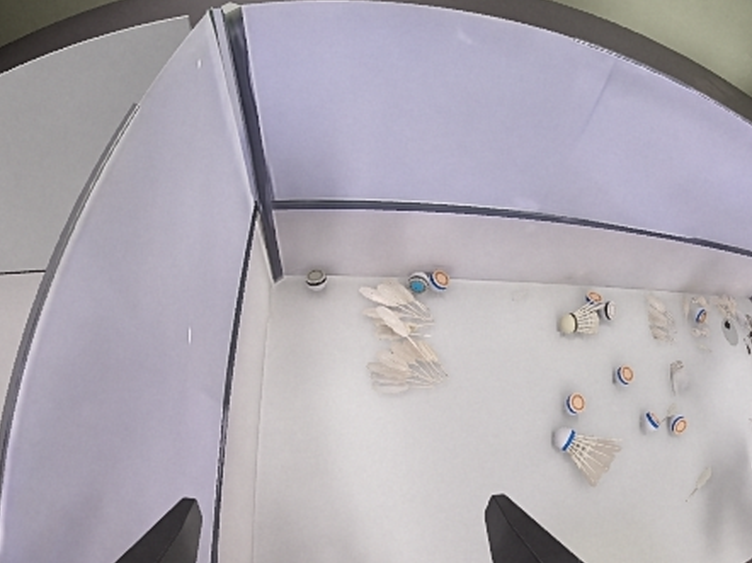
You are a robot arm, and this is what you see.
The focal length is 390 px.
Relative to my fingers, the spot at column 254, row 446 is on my left.
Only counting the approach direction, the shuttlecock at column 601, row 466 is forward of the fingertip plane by 18 centimetres.
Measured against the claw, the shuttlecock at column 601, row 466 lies right.
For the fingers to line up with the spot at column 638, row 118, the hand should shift 28 centimetres to the right.
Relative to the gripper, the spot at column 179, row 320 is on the left.
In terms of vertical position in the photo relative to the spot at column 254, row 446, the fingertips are further down.
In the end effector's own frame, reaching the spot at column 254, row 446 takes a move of 9 centimetres to the left, 19 centimetres down and 24 centimetres forward.
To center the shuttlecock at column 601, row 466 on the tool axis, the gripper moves 30 centimetres to the right and 20 centimetres down.
